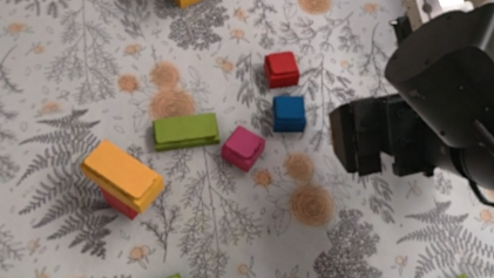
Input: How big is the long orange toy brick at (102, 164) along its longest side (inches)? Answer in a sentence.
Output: In the real world, the longest dimension of the long orange toy brick at (102, 164) is about 2.6 inches.
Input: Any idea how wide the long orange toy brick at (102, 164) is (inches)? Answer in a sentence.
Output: A gripper closing on the long orange toy brick at (102, 164) needs an opening of about 1.4 inches.
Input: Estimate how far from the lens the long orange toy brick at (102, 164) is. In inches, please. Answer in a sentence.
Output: As far as I can tell, the long orange toy brick at (102, 164) is 17.7 inches from the camera.
